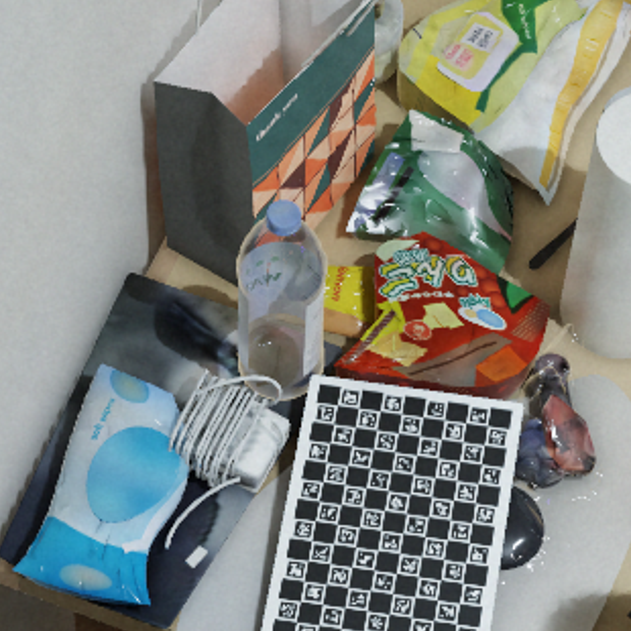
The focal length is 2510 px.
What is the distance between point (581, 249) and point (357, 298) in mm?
236

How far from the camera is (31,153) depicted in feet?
6.70

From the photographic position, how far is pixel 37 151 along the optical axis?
2.06 m

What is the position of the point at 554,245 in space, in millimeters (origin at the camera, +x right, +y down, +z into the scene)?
(238, -70, 2500)

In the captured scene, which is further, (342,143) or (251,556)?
(342,143)

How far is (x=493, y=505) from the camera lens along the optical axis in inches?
90.43

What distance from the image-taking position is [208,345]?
2422 millimetres

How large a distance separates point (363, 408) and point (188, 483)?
0.583 ft

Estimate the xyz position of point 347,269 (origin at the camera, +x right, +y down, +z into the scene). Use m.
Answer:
(0.031, -0.045, 2.452)

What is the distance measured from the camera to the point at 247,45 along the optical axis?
242.7 centimetres

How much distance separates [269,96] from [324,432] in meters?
0.39

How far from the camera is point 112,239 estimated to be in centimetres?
237.4

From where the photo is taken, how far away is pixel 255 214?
2.35 m

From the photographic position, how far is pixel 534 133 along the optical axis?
2548 millimetres

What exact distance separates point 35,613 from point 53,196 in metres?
0.59
